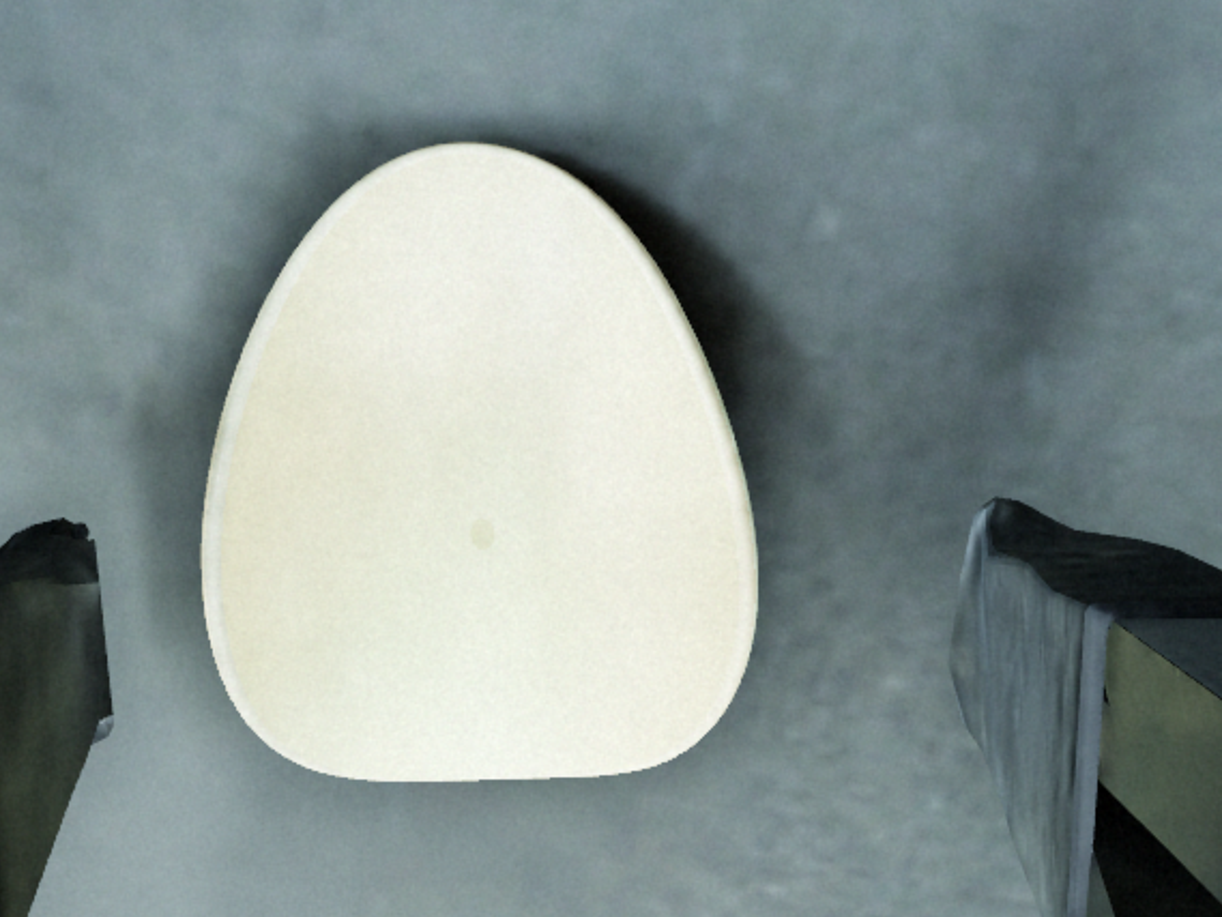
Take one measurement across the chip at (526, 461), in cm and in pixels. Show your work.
True span ≈ 3.2 cm
Edge pixels: (211, 461), (740, 461)
Span in the image = 740 − 211 = 529 px
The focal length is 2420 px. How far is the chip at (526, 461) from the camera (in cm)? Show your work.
Distance = focal length × true span / span in the image = 2420 × 3.2 / 529 = 14.6 cm
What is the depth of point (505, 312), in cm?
15.3
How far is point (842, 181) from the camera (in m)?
0.15
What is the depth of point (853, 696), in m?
0.17
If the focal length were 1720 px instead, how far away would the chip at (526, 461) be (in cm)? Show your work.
Distance = focal length × true span / span in the image = 1720 × 3.2 / 529 = 10.4 cm
